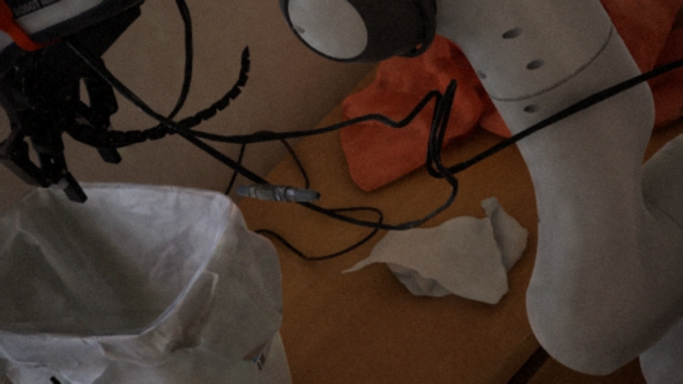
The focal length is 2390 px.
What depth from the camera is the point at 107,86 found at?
2270 mm

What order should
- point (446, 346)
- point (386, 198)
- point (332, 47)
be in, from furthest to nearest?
point (386, 198) → point (446, 346) → point (332, 47)

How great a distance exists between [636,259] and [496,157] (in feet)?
2.608

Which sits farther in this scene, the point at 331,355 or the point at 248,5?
the point at 248,5

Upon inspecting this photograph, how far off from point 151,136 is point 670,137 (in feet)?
2.214

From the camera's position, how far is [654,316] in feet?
6.111

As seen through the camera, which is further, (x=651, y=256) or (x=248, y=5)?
(x=248, y=5)

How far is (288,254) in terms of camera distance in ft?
8.677

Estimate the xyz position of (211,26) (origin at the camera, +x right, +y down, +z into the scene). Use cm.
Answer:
(-14.6, -18.7, 270.6)

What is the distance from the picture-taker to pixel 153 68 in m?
2.659

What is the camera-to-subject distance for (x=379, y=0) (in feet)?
5.772

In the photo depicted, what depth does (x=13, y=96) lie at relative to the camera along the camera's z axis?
218.6 centimetres

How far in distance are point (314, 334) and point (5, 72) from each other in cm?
62.0

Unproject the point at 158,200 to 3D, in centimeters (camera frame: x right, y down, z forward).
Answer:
(-17.7, 0.8, 231.8)

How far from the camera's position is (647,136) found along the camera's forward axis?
1.836 metres

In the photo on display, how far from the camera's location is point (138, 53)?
8.657ft

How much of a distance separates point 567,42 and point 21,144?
0.629 meters
